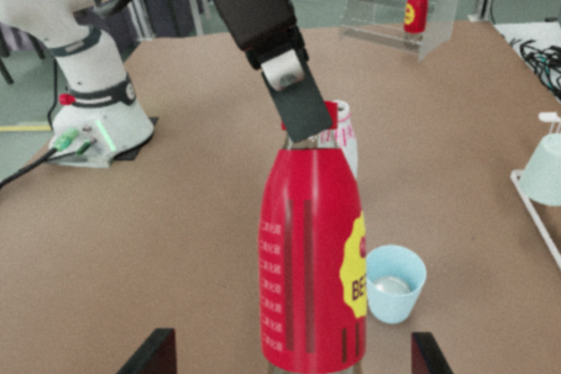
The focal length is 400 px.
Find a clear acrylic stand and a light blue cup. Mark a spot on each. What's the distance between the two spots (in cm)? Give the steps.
Clear acrylic stand: pixel (360, 3), depth ≈ 127.8 cm
Light blue cup: pixel (391, 299), depth ≈ 48.2 cm
Difference in the image plane ≈ 68.4 cm
Depth difference = 127.8 − 48.2 = 79.6 cm
Straight-line distance = √(difference in the image plane² + depth difference²) = √(68.4² + 79.6²) = 105.0 cm
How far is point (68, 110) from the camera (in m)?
0.835
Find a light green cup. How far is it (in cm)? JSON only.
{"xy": [552, 177], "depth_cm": 55.9}
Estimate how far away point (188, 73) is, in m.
1.171
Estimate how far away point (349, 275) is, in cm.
19.3
